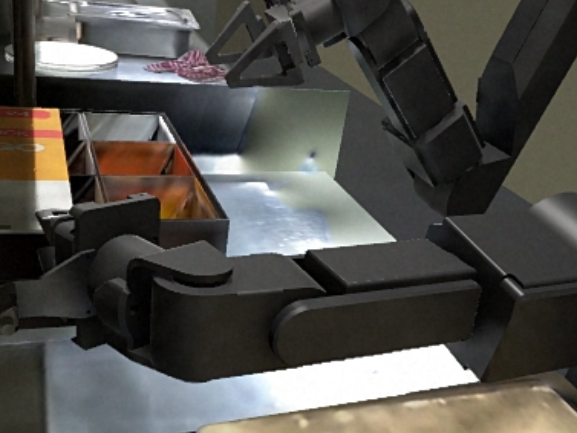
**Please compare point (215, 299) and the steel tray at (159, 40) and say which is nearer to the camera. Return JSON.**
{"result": "point (215, 299)"}

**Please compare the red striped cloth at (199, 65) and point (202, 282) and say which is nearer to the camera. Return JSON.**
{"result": "point (202, 282)"}

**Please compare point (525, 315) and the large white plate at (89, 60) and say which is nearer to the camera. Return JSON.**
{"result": "point (525, 315)"}

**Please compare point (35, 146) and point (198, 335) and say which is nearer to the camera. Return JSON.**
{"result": "point (198, 335)"}

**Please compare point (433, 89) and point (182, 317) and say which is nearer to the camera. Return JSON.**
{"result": "point (182, 317)"}

